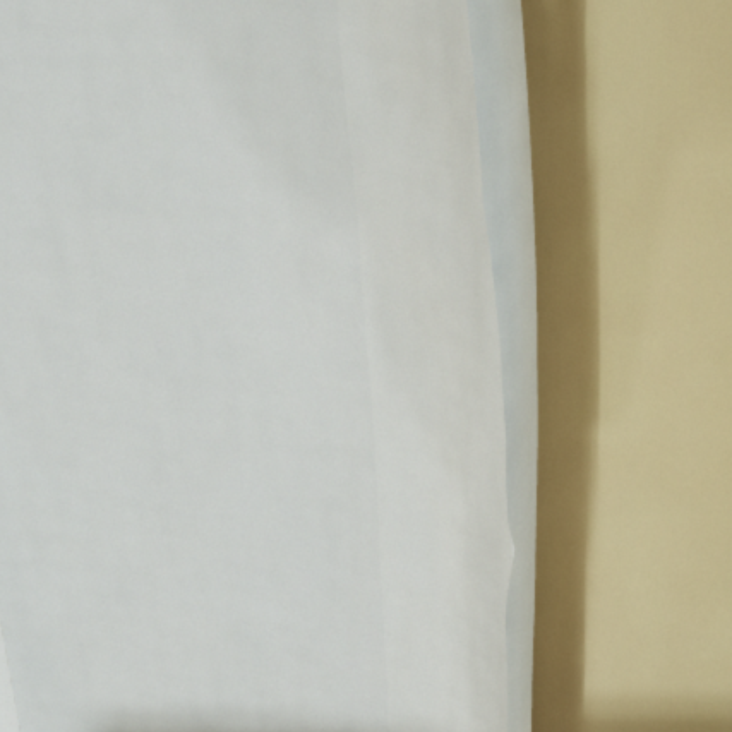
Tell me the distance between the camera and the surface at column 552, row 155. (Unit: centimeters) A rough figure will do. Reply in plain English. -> About 13 cm.
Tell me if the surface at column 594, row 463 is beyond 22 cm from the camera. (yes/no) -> no
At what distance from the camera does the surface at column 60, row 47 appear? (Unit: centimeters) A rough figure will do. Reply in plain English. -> I'd estimate 12 cm.
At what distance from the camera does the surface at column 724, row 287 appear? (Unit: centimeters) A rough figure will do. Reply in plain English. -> 13 cm or so.
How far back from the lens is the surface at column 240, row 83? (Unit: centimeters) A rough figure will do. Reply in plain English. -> 11 cm or so.
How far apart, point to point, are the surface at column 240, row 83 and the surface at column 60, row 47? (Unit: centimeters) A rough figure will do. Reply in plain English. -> Straight line: 2 cm.
